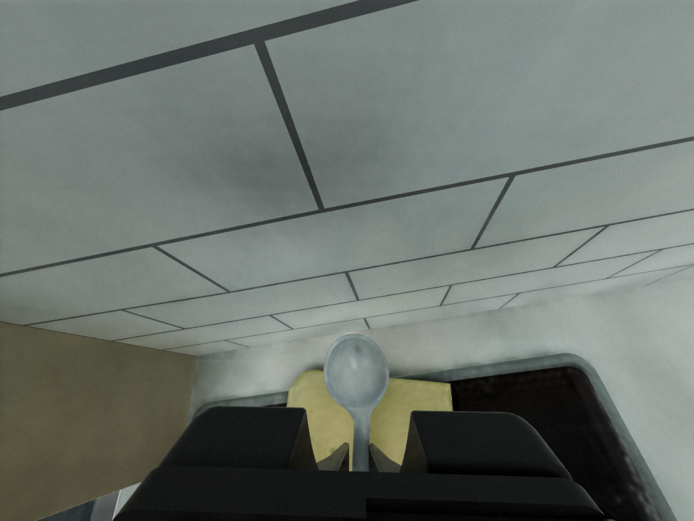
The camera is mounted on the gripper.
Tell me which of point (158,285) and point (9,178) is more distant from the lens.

point (158,285)

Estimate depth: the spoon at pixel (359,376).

15.1cm

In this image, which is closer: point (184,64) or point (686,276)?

point (184,64)

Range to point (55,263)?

7.2cm

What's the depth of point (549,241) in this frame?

9.9cm

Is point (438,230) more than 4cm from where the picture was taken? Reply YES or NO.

YES

